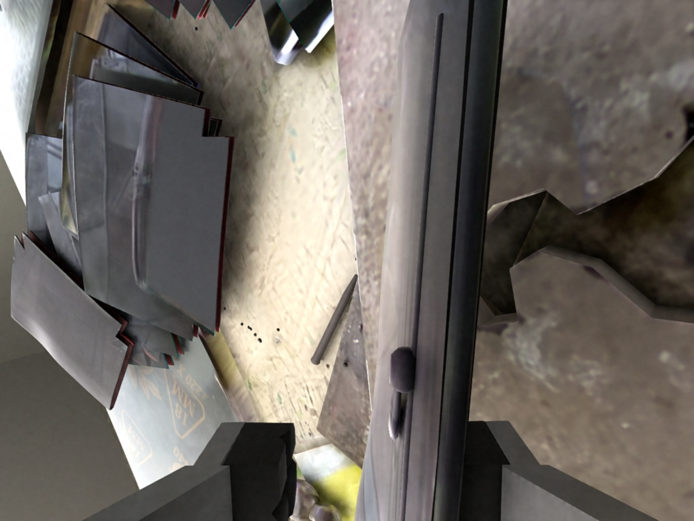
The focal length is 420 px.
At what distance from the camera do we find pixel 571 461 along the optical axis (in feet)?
0.646

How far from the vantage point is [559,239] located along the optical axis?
20.4cm

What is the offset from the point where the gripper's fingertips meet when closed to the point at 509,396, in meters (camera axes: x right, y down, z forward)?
(0.078, 0.028, 0.121)

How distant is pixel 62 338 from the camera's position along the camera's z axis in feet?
1.710

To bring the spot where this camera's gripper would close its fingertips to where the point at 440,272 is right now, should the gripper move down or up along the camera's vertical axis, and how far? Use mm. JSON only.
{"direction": "up", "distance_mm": 38}

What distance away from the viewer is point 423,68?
88 mm

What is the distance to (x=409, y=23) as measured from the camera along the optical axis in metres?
0.131

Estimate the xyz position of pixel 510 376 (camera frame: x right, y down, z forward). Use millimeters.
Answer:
(81, 57, 208)

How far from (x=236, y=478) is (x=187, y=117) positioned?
30.5cm

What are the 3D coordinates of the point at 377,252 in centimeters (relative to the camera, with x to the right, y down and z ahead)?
(1.8, -0.5, 24.6)

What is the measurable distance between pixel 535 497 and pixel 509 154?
0.159m

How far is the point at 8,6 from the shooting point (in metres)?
0.441

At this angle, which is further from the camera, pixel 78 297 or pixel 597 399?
pixel 78 297

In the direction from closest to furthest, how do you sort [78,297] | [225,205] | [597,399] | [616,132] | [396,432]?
[396,432], [616,132], [597,399], [225,205], [78,297]

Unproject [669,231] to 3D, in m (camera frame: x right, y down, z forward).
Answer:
(0.135, -0.012, 0.177)

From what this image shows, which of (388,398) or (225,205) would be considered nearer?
(388,398)

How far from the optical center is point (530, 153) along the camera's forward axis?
7.29 inches

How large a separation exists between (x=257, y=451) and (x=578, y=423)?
174 mm

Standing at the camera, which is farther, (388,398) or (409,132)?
(388,398)

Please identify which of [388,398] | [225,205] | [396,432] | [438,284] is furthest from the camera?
[225,205]

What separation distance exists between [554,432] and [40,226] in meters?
0.572

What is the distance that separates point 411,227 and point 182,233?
307 mm

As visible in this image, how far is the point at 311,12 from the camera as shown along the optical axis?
28.0 cm

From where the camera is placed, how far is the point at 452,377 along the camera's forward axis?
6.1 centimetres

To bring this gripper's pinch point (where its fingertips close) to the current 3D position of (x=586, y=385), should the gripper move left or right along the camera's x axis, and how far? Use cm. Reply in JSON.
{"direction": "right", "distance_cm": 10.3}

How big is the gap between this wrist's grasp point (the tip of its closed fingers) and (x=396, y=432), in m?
0.008

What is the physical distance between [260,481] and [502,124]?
0.579 ft
